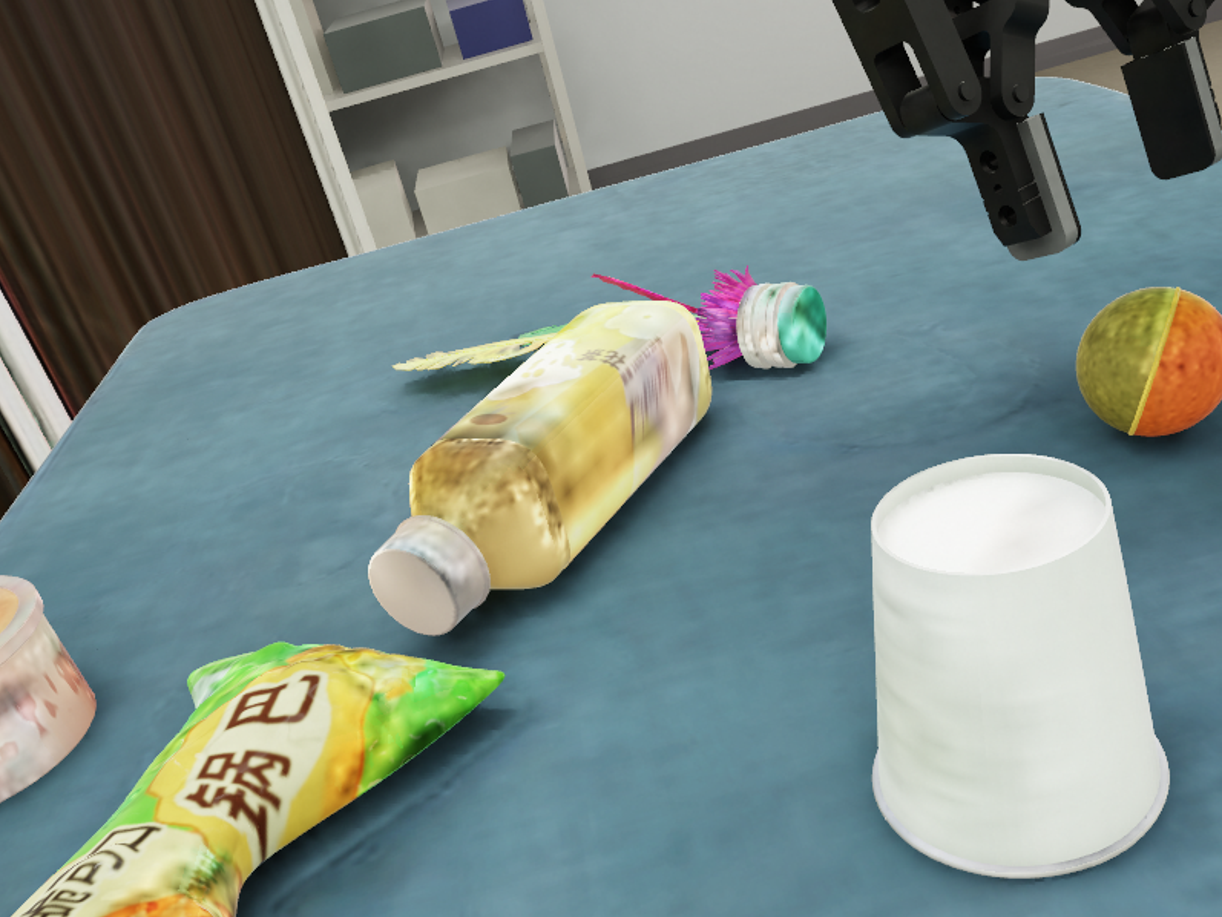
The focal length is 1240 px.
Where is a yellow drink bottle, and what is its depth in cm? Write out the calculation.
Location: (611, 359)
Opposite edges: (510, 375), (634, 491)
Size in pixels = √((634 - 510)² + (491 - 375)²) = 170 px
True size ≈ 6.7 cm
Distance = focal length × true size / size in pixels = 1240 × 6.7 / 170 = 48.9 cm
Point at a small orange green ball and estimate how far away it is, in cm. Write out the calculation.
Location: (1158, 368)
Opposite edges: (1156, 286), (1156, 435)
Size in pixels = 435 - 286 = 149 px
True size ≈ 5.2 cm
Distance = focal length × true size / size in pixels = 1240 × 5.2 / 149 = 43.3 cm
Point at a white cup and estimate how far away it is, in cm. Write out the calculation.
Location: (1035, 756)
Opposite edges: (952, 461), (1042, 876)
Size in pixels = √((1042 - 952)² + (876 - 461)²) = 425 px
True size ≈ 10.3 cm
Distance = focal length × true size / size in pixels = 1240 × 10.3 / 425 = 30.1 cm
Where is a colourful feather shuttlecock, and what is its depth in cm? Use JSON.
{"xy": [771, 315], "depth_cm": 56.3}
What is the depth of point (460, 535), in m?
0.42
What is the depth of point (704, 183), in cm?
89.4
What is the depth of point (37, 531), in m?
0.63
